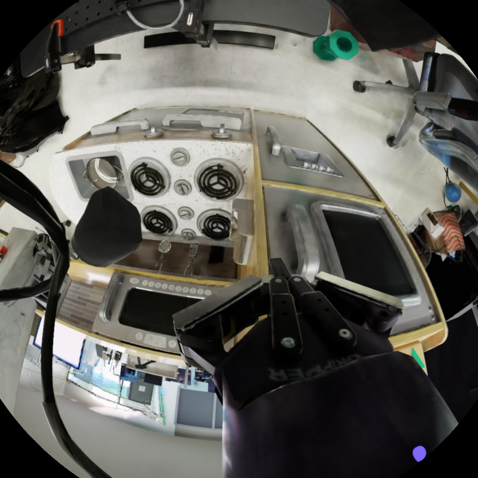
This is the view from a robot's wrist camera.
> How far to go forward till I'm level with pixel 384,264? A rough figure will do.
Around 0.04 m.
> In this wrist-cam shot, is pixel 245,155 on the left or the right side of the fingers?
Left.
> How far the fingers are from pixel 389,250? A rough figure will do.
Around 0.20 m.
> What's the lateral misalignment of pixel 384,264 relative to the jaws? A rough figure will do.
Right 0.17 m.
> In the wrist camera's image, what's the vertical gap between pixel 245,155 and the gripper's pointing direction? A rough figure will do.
Up 0.13 m.
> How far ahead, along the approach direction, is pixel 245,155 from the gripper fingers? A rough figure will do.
Around 0.34 m.
